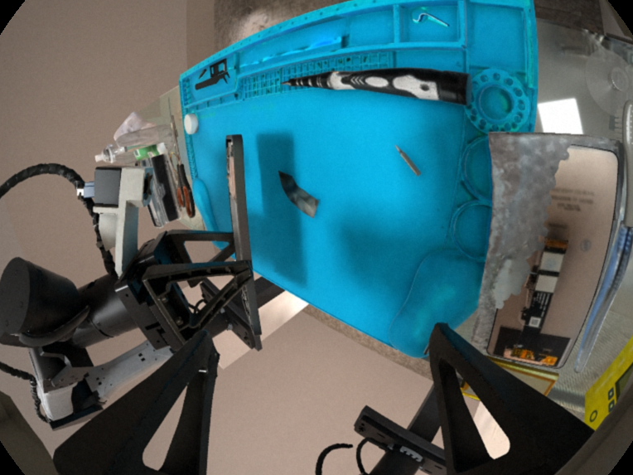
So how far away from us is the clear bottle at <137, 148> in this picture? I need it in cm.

37.6

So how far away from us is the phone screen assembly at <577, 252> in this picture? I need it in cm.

10.0

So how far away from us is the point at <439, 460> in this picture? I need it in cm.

24.8

